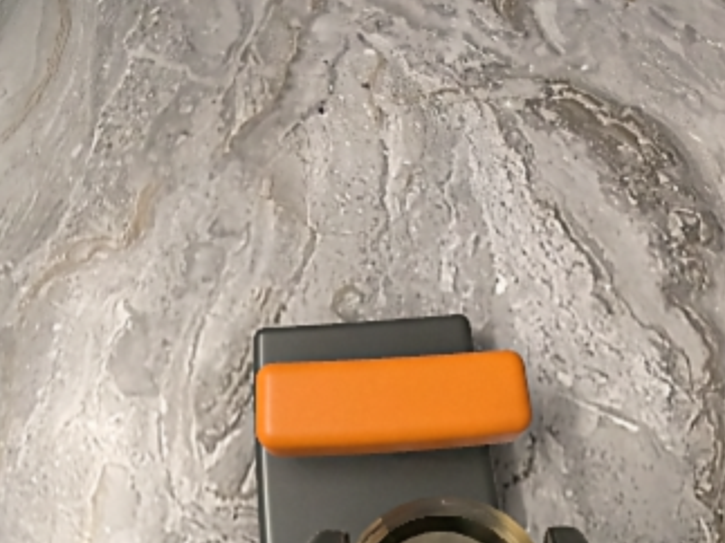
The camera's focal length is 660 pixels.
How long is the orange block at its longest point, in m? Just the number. 0.072
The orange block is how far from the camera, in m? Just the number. 0.164
